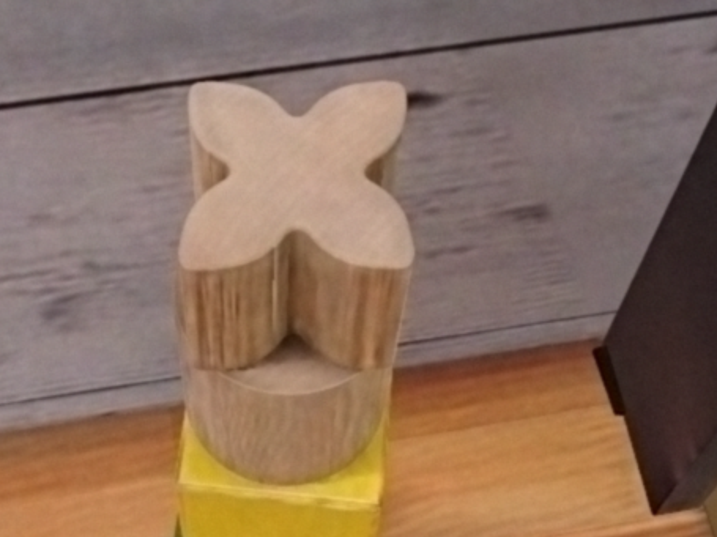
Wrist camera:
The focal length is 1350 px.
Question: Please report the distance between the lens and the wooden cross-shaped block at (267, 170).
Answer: Its depth is about 14 cm.

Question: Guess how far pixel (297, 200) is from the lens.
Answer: I'd say 14 cm.

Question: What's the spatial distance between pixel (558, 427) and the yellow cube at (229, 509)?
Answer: Best guess: 15 cm.

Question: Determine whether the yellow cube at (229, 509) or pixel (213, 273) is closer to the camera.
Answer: Pixel (213, 273) is the nearer one.

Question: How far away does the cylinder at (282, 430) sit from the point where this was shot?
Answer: 17 cm.

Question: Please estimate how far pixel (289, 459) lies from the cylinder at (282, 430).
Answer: Straight line: 1 cm.

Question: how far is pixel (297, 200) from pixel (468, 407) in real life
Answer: 19 cm or so.

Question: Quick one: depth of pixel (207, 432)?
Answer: It's 18 cm away.

